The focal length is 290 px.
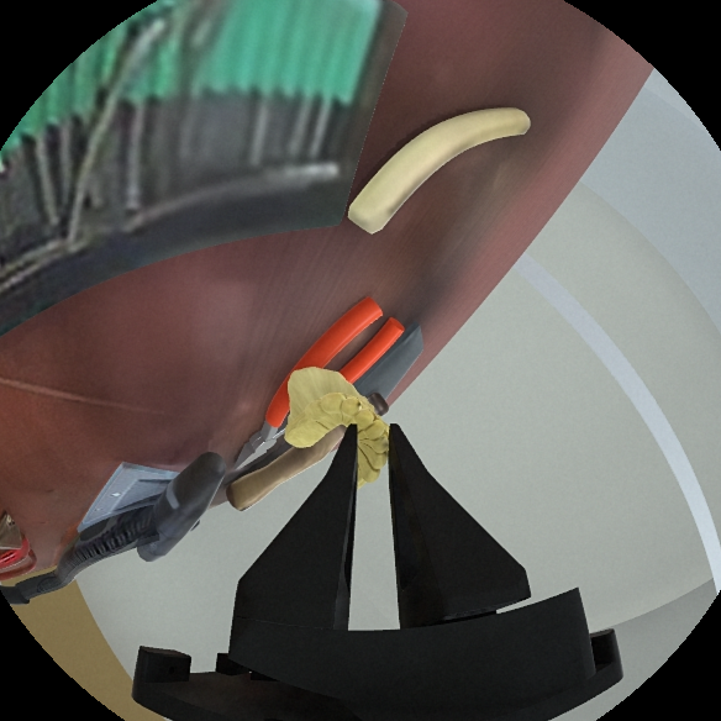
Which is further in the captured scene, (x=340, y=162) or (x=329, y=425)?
(x=329, y=425)

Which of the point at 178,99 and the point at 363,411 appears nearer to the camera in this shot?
the point at 178,99

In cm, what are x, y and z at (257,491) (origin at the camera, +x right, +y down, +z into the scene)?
(-7.9, 9.9, 19.6)

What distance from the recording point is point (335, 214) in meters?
0.072

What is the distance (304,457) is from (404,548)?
12.9cm

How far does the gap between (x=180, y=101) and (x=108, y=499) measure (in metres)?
0.168

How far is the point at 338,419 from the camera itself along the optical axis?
0.395ft

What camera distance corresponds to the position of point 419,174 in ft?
0.228

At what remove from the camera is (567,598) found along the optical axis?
1.28 inches

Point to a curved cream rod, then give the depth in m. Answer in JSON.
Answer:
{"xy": [419, 156], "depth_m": 0.066}

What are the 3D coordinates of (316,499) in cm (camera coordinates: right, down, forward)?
(-1.1, 3.5, 6.7)

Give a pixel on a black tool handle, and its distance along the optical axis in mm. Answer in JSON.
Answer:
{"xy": [199, 490], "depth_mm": 114}

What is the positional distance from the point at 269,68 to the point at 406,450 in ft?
0.343

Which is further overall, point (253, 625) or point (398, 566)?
point (398, 566)

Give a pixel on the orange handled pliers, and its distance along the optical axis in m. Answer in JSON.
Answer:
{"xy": [322, 357], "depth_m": 0.126}

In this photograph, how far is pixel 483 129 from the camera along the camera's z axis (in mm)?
65

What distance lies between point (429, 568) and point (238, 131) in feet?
0.306

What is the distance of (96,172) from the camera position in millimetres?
27

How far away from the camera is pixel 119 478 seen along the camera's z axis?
0.311ft

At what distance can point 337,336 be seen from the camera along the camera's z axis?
123mm
